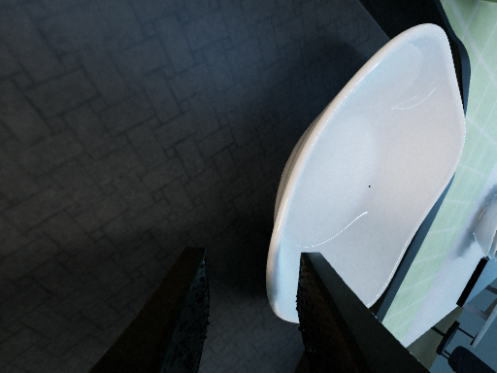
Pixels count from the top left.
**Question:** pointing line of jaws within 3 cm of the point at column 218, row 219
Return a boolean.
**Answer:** True

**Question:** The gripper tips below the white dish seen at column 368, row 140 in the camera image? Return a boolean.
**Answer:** True.

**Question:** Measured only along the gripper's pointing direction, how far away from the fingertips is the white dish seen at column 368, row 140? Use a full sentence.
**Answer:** Along the gripper's pointing direction, the white dish seen at column 368, row 140 lies ahead of the fingertips by 8.0 cm.

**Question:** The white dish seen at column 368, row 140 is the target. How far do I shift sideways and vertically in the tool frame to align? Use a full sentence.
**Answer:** To center the white dish seen at column 368, row 140 on the tool axis, the gripper moves 6.3 cm right and 2.2 cm up.

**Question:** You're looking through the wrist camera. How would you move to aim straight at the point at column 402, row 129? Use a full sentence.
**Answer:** The lateral and vertical move bringing the gripper in line with the point at column 402, row 129 is 8.0 cm right and 2.8 cm up.

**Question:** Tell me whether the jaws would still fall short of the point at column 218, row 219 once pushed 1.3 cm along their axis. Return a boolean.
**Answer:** True

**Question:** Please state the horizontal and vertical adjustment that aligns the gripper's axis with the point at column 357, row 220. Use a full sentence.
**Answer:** The in-plane displacement from the gripper axis to the point at column 357, row 220 amounts to 6.5 cm right and 2.7 cm down.

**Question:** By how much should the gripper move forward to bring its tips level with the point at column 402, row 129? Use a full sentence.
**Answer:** Moving straight along its axis, the tool tip reaches the level of the point at column 402, row 129 after 8.2 cm.

